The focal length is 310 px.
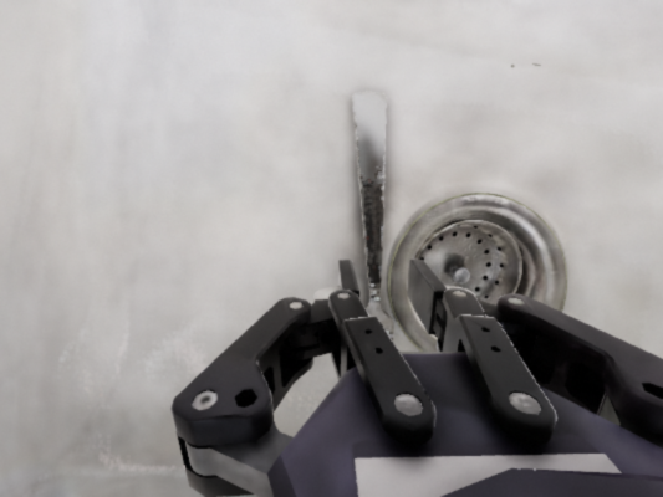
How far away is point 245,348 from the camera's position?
0.09 m

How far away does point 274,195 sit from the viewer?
0.624ft

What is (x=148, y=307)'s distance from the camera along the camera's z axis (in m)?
0.18

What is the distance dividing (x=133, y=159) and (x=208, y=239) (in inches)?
2.48

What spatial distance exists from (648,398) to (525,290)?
0.521 ft

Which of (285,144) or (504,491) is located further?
(285,144)

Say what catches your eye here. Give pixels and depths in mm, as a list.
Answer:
- fork (375, 185): 187 mm

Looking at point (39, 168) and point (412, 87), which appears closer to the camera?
point (39, 168)

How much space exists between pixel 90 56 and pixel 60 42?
0.043 feet

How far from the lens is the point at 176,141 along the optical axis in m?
0.18

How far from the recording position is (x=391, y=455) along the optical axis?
0.209 ft

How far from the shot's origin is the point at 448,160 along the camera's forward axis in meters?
0.20

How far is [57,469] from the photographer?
17.4 cm

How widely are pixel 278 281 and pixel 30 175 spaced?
0.14m

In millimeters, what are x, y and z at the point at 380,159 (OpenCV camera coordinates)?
(29, -53, 188)

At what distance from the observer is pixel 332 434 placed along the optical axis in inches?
2.73

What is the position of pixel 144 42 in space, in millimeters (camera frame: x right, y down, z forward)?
(-109, -120, 179)
